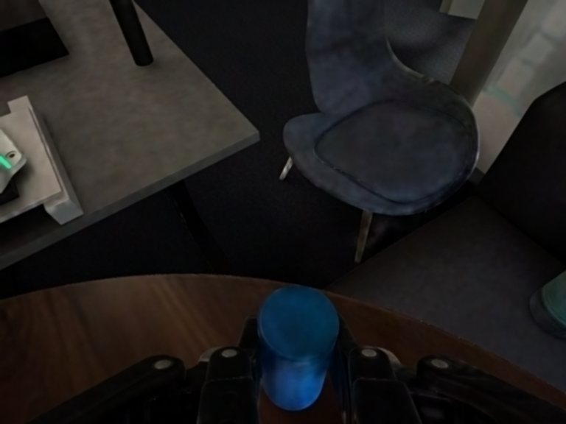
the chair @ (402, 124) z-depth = 1.21 m
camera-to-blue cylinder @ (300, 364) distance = 0.11 m
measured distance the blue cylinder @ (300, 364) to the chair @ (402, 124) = 1.23 m
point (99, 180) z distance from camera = 0.61 m
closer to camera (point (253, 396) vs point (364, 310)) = point (253, 396)
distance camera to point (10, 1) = 0.81 m
